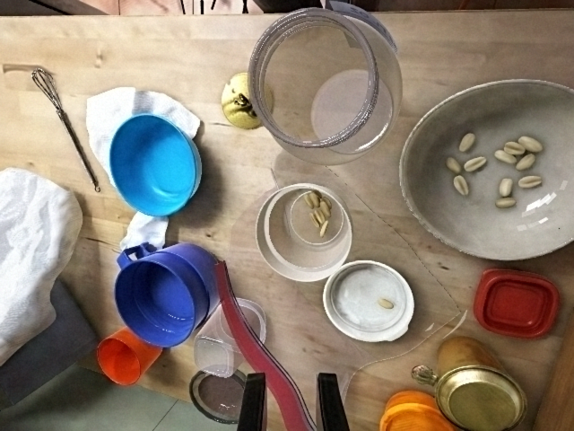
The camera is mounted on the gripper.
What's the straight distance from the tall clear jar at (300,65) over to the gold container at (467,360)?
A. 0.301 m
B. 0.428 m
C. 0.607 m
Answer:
A. 0.301 m
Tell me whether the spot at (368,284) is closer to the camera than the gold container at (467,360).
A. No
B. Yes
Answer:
A. No
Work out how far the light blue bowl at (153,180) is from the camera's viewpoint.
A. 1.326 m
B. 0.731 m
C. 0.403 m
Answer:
C. 0.403 m
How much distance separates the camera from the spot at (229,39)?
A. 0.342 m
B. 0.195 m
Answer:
A. 0.342 m
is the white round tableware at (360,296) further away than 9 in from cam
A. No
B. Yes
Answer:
B. Yes
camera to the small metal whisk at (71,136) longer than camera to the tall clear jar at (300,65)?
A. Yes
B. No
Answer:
A. Yes
